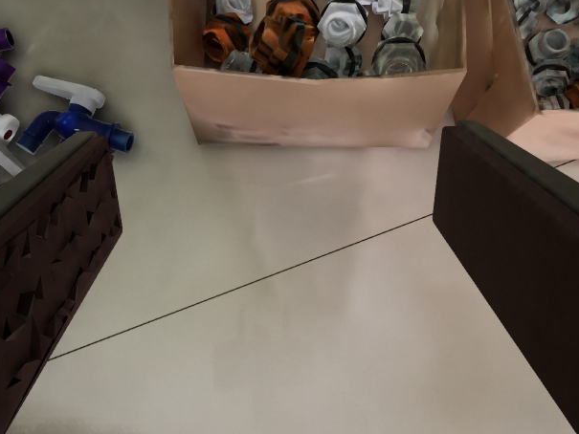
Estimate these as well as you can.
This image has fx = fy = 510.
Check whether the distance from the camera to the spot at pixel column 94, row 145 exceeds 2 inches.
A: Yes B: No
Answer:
A
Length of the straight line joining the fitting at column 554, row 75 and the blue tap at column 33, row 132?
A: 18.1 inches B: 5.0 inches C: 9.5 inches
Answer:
A
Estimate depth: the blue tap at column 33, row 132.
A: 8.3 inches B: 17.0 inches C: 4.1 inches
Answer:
B
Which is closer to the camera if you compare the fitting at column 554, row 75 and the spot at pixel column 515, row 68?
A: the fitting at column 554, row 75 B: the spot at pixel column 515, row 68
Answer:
B
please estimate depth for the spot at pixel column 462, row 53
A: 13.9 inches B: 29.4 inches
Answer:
A
